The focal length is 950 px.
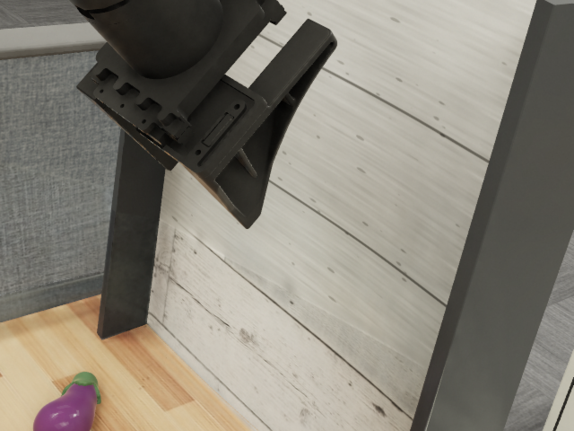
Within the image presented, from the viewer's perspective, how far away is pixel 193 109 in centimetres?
47.6

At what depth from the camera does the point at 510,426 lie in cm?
177.4

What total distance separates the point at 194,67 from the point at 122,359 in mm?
396

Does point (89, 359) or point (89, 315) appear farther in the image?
point (89, 315)

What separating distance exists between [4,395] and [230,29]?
404 mm

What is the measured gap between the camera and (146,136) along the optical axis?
49.4 cm

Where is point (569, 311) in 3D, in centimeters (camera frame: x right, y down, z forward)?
(64.7, 21.8, 217.6)

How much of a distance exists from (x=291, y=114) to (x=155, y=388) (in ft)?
1.183

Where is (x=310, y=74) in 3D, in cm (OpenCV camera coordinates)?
(1.2, -7.3, 48.8)

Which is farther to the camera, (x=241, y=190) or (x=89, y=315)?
(x=89, y=315)

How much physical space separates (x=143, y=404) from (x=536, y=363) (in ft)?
4.506

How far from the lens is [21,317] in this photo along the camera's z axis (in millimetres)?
834

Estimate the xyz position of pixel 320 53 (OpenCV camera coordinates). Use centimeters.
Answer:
(1.7, -8.2, 48.0)

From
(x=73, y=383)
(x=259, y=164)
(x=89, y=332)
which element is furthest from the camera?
(x=89, y=332)

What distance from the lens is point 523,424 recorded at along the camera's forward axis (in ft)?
5.863

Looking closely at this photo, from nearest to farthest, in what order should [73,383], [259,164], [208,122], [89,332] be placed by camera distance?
1. [208,122]
2. [259,164]
3. [73,383]
4. [89,332]

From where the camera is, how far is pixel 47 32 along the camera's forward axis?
79.0 cm

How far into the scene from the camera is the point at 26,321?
2.725ft

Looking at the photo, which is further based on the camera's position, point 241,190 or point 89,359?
point 89,359

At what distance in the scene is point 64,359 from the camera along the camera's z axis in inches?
31.24

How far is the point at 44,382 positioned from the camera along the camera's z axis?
0.764 meters

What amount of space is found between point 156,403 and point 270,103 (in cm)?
36.9

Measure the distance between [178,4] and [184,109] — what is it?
0.051 meters
